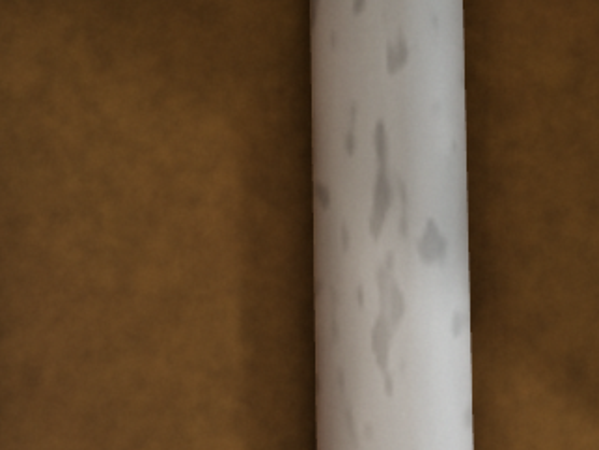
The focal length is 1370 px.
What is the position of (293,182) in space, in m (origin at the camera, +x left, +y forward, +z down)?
(0.001, 0.163, -0.005)

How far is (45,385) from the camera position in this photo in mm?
163

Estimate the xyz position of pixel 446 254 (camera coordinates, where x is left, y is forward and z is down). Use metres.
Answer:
(-0.016, 0.148, 0.003)

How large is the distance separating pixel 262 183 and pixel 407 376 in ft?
0.105

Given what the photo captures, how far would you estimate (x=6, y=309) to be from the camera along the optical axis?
16.4cm

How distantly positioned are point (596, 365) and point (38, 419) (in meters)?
0.066

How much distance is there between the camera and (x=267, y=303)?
0.162 metres

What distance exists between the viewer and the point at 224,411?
0.161 metres

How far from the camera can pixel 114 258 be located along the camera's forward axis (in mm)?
164

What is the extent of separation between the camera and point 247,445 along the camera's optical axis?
0.526ft

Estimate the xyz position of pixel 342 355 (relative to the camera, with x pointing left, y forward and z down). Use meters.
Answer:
(-0.005, 0.148, 0.014)

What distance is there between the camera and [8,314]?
0.164 metres

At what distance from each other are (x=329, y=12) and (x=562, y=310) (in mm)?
44

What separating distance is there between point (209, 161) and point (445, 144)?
30mm

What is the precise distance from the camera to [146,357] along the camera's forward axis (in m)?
0.162

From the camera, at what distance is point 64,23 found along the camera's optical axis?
167 mm
